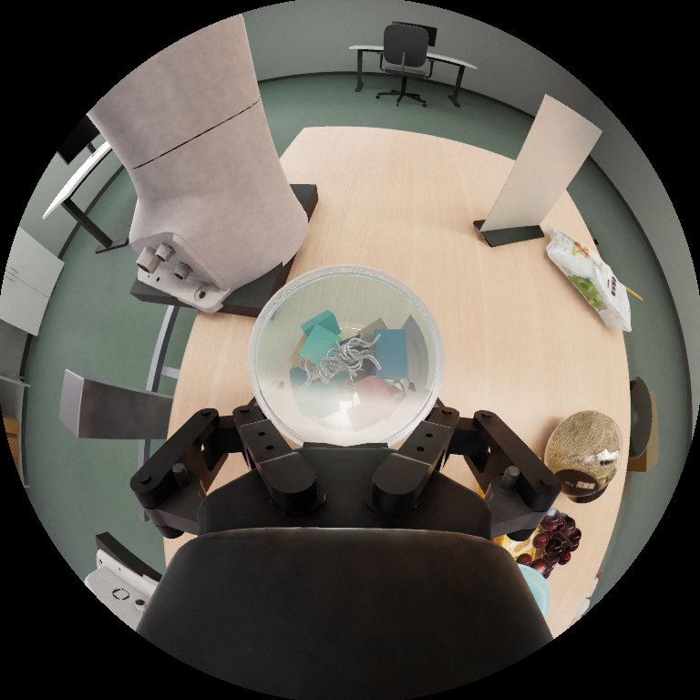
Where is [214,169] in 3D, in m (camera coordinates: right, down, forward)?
(-0.084, -0.111, 0.105)

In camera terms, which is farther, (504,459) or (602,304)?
(602,304)

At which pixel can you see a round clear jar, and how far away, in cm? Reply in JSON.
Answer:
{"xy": [598, 438], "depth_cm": 11.4}

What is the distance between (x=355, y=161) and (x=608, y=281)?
1.339 feet

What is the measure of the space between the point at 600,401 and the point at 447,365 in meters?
0.241

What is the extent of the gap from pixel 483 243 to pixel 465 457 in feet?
0.841

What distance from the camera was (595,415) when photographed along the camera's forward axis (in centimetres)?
13.3

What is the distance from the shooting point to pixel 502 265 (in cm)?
23.9

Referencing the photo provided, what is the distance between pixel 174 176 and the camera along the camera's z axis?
0.094 metres

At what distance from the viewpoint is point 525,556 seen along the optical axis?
0.377ft

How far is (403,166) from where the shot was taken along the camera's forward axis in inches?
11.45

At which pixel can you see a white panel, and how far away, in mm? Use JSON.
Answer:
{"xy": [544, 180], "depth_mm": 158}

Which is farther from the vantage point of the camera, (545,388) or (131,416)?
(131,416)

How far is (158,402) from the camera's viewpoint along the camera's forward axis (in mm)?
328

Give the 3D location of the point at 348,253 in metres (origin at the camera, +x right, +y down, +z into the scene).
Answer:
(-0.001, -0.100, 0.241)

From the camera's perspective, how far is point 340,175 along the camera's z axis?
0.926 feet

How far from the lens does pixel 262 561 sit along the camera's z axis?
0.019 m

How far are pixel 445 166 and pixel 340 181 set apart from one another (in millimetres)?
182

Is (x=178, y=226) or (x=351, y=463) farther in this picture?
(x=178, y=226)
